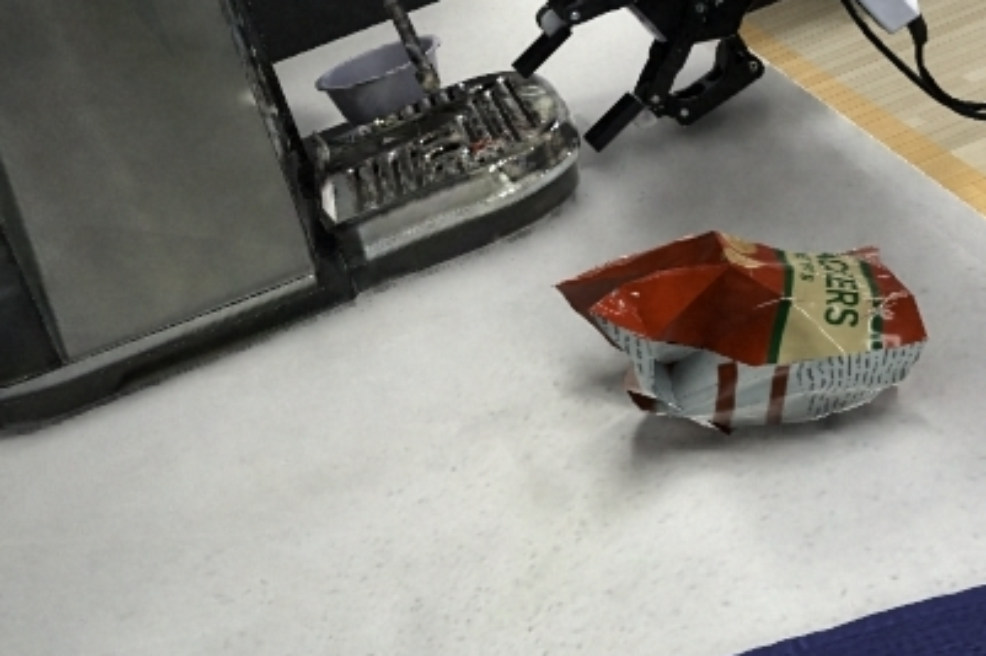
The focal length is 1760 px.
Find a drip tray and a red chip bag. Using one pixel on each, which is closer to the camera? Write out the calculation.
Drip tray: at (394, 224), depth ≈ 91.1 cm
Red chip bag: at (751, 328), depth ≈ 62.4 cm
Compare the depths: 62.4 < 91.1
Closer: red chip bag
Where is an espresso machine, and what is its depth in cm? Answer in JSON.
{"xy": [20, 133], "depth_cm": 86.6}
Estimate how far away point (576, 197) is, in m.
0.96
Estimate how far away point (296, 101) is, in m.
1.39
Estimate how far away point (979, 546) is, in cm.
53.9
